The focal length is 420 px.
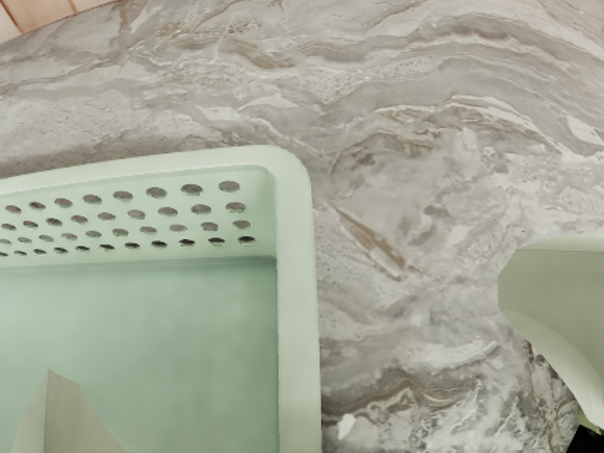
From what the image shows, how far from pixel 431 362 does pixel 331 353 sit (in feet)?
0.164

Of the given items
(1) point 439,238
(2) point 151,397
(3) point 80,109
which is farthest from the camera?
(3) point 80,109

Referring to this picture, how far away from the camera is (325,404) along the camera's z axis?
0.188 metres

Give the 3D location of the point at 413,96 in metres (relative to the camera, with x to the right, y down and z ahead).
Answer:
(0.073, -0.086, 0.263)

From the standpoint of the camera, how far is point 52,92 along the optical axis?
11.33 inches

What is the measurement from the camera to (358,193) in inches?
9.21

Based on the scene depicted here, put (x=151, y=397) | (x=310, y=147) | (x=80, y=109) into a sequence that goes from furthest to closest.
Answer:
(x=80, y=109), (x=310, y=147), (x=151, y=397)

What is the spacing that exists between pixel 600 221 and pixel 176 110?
28.3 centimetres

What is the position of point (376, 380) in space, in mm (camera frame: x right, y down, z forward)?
(36, 73, 191)

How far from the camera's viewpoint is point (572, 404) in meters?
0.179

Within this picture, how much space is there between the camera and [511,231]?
22.2 cm

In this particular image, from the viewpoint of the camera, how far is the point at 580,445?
12 millimetres

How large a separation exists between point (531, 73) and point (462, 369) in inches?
8.82

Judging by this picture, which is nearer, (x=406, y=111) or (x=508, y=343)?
(x=508, y=343)

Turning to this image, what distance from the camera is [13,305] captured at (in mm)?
211

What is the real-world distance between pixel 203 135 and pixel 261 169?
12.4cm

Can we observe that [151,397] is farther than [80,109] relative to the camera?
No

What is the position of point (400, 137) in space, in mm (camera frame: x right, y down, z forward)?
(60, -55, 249)

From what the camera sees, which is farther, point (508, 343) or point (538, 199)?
point (538, 199)

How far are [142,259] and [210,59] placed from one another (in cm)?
15.7

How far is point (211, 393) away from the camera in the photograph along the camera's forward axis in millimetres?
189

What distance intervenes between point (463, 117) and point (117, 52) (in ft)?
0.862

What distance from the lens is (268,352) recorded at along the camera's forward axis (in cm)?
19.7
